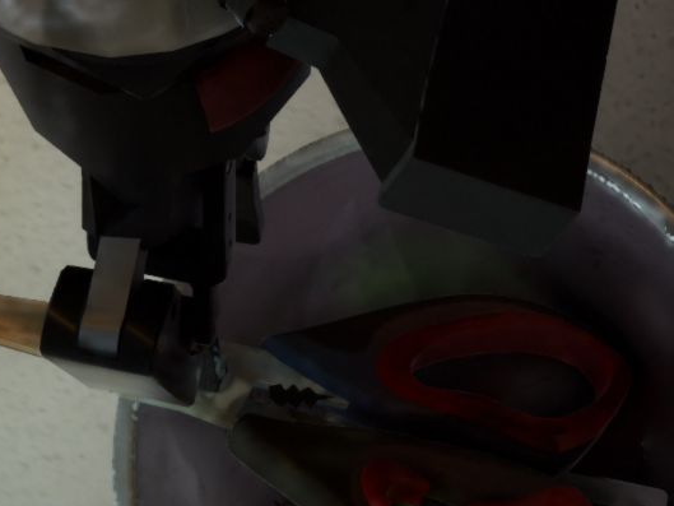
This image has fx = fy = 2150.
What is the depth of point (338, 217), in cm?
67.3
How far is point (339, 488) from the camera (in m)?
0.627
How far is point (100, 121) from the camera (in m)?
0.456
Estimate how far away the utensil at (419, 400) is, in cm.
65.3
